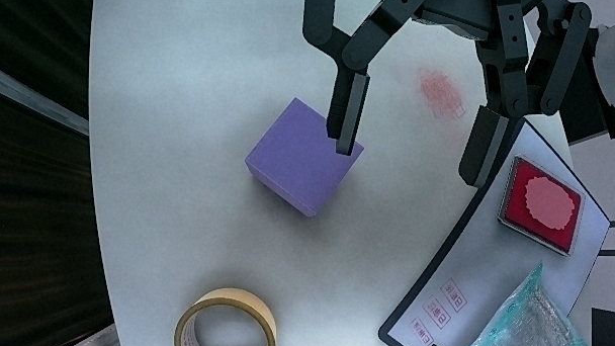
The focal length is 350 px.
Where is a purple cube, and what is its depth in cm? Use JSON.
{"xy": [309, 168], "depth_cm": 27.3}
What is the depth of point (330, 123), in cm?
15.5
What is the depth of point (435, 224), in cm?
33.6
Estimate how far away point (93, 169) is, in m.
0.333
